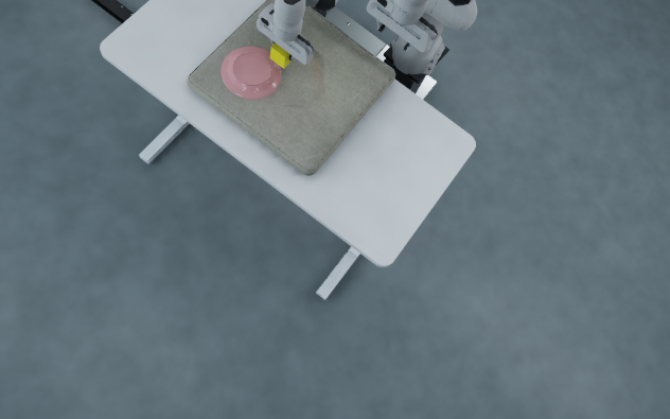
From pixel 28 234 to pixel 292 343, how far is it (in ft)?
3.830

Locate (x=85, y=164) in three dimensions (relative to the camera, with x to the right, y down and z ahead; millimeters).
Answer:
(-1076, -191, 2546)

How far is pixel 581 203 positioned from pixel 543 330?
2.278 feet

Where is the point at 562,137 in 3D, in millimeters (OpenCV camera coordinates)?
(1170, -370, 3019)

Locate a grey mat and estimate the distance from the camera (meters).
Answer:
(300, 121), 1.925 meters

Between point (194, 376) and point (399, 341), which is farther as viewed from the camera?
point (399, 341)

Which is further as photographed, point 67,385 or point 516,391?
point 516,391

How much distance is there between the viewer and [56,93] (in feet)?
8.633

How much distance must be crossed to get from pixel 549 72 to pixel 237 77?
1.933 m

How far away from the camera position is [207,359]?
2363mm

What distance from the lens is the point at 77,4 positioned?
279.7 cm

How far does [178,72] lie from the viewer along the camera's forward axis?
6.447 feet

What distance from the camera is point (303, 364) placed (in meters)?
2.420

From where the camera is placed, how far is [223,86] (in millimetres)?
1920

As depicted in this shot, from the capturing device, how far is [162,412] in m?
2.269

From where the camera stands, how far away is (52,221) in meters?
2.443

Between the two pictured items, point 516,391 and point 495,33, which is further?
point 495,33

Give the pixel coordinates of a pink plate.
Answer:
[251,82]

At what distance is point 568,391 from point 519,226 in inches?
30.65
